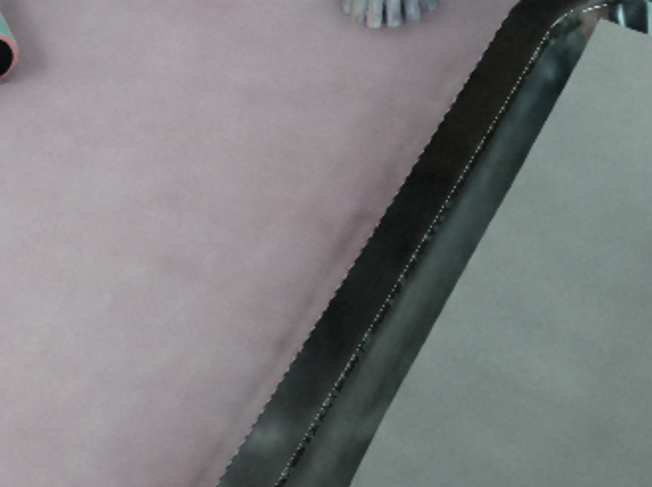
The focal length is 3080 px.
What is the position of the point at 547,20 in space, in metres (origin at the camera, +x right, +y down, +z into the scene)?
(0.054, -0.054, 0.750)

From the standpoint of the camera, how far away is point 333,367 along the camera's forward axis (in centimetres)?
67.1

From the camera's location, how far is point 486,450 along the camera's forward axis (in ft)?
2.17

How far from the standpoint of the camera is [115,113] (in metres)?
0.76

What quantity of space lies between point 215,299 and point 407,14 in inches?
4.23

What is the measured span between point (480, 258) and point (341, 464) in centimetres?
6.4

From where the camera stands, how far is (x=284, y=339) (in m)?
0.70

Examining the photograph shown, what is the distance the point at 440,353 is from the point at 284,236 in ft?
0.21

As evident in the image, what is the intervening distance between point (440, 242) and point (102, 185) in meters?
0.09

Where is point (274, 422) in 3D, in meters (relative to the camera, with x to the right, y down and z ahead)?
(-0.011, 0.038, 0.659)

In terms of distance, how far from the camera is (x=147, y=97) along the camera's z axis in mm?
763

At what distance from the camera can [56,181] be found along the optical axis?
0.74m

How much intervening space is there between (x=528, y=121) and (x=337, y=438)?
11.0 centimetres

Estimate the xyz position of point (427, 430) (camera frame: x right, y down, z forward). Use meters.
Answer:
(0.022, 0.040, 0.662)

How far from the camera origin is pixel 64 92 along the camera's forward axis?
766 mm

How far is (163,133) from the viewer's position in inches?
29.67

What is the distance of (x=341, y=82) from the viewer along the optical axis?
2.508ft
